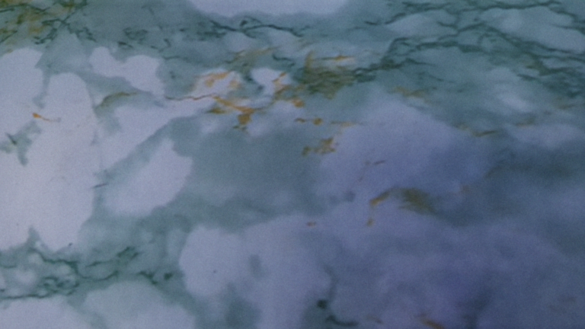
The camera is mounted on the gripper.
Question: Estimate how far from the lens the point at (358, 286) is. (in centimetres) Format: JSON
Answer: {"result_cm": 18.2}

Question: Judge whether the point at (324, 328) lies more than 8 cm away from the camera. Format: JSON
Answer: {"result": true}

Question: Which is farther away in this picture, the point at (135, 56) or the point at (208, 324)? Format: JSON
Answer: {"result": "point at (135, 56)"}

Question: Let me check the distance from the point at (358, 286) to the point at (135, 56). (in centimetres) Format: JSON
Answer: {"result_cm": 14.0}

